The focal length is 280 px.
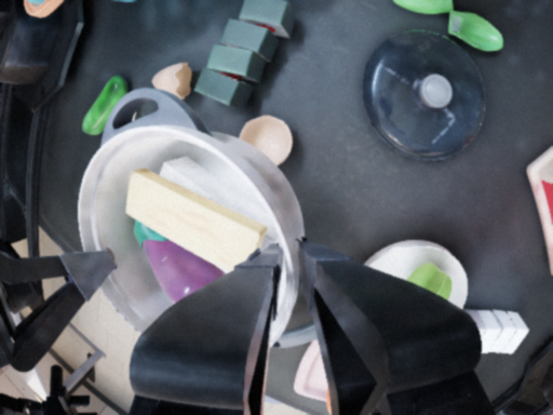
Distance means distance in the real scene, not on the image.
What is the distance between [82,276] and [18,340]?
49 mm

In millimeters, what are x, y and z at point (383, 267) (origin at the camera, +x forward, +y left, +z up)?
(249, -104, -58)

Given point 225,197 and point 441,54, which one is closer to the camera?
point 225,197

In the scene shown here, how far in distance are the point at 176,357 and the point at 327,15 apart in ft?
0.84

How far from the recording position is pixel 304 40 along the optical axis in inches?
8.24

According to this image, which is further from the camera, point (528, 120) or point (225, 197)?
point (528, 120)

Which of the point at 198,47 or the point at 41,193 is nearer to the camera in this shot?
the point at 198,47

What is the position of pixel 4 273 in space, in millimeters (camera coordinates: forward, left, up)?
(73, 113, -28)

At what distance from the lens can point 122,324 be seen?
1.59 meters

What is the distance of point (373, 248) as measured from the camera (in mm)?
250

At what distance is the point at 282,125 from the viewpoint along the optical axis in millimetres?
223

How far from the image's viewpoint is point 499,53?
0.546 feet

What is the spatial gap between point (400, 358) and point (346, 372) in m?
0.04

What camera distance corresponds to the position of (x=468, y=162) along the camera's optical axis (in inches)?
8.09

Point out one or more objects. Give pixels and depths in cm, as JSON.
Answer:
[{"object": "green block", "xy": [212, 86], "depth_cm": 20.3}, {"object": "dark round cookware", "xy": [399, 94], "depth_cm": 19.2}, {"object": "white block", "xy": [508, 323], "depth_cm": 20.8}]

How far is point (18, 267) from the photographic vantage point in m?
0.08

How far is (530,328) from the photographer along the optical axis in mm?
228

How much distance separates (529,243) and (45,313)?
39.6cm
